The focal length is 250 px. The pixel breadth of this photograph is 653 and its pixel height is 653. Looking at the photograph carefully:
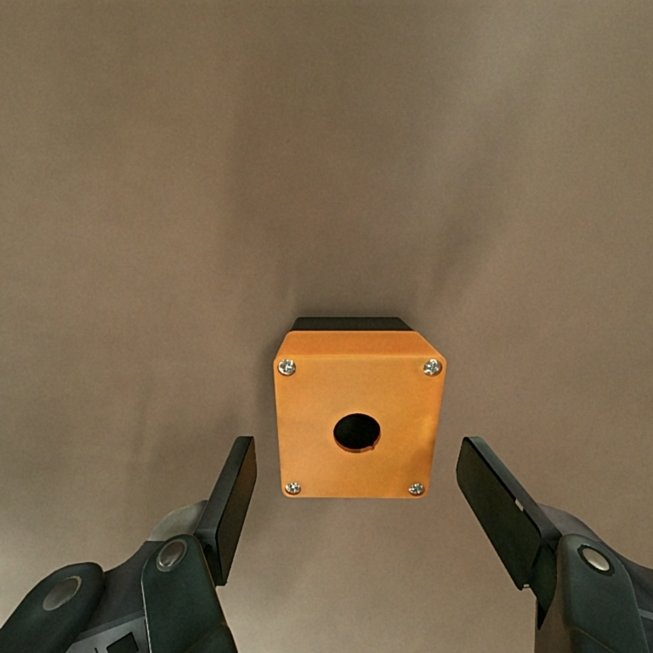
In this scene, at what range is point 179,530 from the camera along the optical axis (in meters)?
0.07

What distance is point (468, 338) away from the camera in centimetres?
16.9

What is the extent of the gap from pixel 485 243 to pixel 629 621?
0.15m

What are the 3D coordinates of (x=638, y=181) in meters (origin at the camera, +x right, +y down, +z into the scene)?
(0.174, -0.081, 0.141)

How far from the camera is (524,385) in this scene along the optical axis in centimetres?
17.8

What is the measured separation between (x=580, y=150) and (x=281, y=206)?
0.17m

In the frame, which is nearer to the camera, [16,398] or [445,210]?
[445,210]

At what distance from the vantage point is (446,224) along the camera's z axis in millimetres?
148

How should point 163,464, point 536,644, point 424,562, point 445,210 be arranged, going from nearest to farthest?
point 536,644
point 445,210
point 163,464
point 424,562

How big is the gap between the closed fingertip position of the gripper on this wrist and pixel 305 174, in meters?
0.14

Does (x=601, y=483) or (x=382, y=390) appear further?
(x=601, y=483)

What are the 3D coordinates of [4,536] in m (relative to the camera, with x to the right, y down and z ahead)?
(-0.287, 0.188, 0.226)

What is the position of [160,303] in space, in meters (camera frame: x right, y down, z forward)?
(-0.107, -0.015, 0.164)

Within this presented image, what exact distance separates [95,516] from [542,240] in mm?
397

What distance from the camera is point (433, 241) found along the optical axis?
5.96 inches

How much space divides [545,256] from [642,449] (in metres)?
0.18

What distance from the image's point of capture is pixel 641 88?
0.424 feet

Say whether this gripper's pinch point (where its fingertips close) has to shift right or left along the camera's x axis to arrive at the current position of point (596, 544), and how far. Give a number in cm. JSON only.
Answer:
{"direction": "right", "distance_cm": 5.4}

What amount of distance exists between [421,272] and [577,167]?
0.10 metres

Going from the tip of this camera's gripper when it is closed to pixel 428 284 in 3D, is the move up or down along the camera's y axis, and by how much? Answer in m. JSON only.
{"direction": "up", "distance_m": 0.075}

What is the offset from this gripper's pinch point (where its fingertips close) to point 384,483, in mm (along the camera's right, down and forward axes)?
(16, 26, 5)

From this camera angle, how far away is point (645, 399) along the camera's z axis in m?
0.18

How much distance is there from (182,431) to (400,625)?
298mm

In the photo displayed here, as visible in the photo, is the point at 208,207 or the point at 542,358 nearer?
the point at 208,207

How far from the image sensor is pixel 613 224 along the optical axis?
14.8 centimetres

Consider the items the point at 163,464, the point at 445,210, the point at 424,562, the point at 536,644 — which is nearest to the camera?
the point at 536,644

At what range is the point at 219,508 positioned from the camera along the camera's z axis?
0.07 meters
